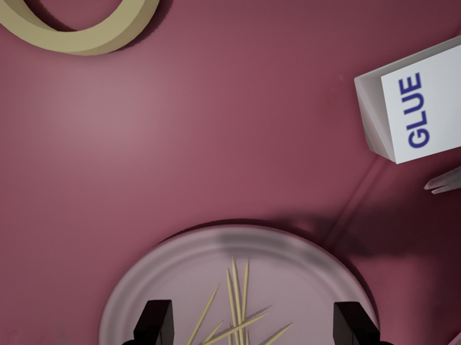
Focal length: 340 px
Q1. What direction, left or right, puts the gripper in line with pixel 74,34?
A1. left

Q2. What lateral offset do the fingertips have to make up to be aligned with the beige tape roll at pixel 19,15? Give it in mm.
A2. 94 left

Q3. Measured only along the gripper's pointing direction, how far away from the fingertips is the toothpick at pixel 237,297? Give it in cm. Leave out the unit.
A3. 5.7

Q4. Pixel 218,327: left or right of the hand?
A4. left

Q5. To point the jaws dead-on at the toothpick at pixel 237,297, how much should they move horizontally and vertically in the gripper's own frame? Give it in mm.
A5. 4 left and 27 down

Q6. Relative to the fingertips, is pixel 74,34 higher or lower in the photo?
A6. Higher

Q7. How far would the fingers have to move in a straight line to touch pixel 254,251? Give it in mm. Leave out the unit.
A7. 56

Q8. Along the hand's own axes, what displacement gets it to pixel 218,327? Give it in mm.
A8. 15 left, 47 down and 60 forward

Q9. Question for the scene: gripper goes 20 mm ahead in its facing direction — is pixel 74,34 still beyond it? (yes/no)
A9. Yes

